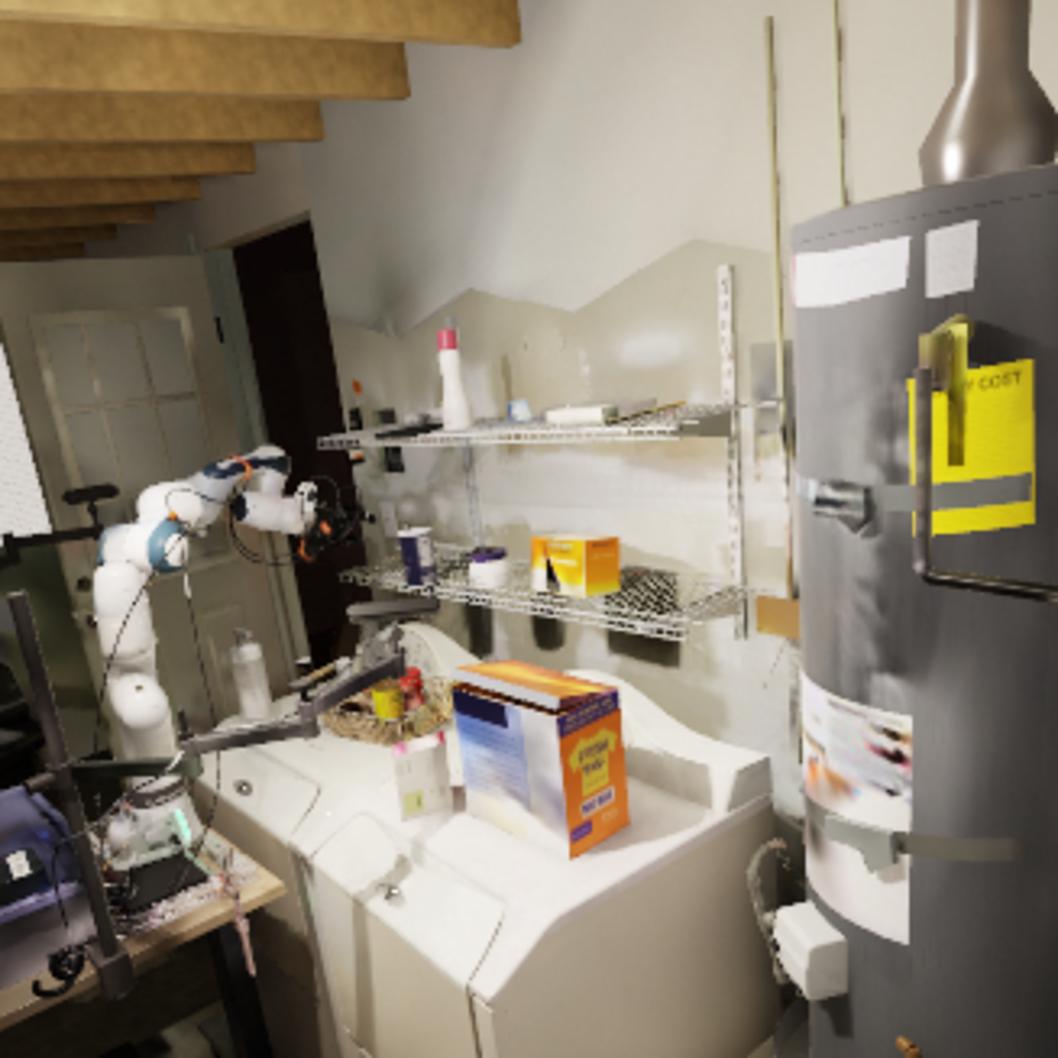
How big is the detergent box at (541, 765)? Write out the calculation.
Actual size ≈ 32.9 cm
Opposite edges: (533, 666), (548, 850)
Size in the image = sqrt((548 - 533)^2 + (850 - 666)^2) = 185 px
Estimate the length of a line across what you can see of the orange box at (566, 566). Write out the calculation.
Actual size ≈ 20.2 cm
Opposite edges: (530, 566), (620, 566)
Size in the image = 620 - 530 = 90 px
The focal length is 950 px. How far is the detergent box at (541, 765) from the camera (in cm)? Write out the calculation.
Distance = focal length * actual size / size in the image = 950 * 32.9 / 185 = 168.9 cm
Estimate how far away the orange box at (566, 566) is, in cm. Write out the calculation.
Distance = focal length * actual size / size in the image = 950 * 20.2 / 90 = 213.2 cm
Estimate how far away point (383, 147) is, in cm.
251.2
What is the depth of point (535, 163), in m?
2.136
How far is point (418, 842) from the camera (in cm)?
179.9
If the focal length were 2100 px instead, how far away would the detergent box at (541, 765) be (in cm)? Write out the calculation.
Distance = focal length * actual size / size in the image = 2100 * 32.9 / 185 = 373.5 cm
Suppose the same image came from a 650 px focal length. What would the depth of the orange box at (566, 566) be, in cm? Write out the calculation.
Distance = focal length * actual size / size in the image = 650 * 20.2 / 90 = 145.9 cm
